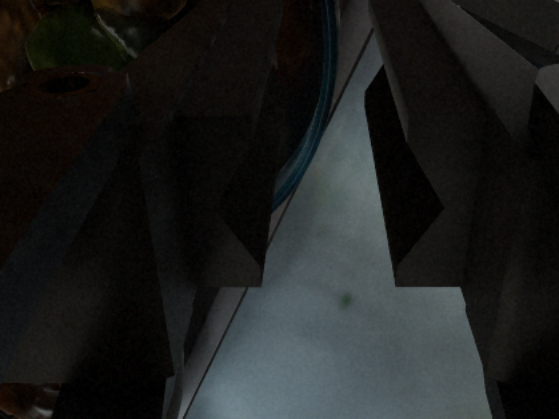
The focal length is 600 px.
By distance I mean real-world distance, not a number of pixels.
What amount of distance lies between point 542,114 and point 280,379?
217mm

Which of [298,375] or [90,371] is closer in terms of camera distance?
[90,371]

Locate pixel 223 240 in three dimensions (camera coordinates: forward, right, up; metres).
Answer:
(0.065, -0.006, -0.003)

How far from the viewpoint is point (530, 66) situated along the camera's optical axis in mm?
65

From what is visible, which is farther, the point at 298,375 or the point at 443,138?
the point at 298,375

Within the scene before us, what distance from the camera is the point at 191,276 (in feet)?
0.22

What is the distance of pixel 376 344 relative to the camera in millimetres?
220

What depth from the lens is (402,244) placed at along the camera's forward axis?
0.221 ft

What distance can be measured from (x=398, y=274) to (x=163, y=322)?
26 millimetres

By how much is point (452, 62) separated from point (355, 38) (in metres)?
0.08

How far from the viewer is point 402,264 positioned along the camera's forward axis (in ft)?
0.22

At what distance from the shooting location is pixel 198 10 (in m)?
0.09

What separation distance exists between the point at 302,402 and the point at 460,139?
0.21 meters

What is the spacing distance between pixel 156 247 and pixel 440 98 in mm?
32

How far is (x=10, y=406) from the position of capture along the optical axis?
19.9 centimetres

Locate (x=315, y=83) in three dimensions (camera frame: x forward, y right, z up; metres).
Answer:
(0.126, 0.008, 0.027)

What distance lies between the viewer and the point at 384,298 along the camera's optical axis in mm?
208

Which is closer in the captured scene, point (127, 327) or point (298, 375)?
point (127, 327)

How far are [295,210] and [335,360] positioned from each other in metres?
0.07

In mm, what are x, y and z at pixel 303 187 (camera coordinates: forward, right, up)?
(195, 8, 7)

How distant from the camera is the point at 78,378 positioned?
0.06 meters
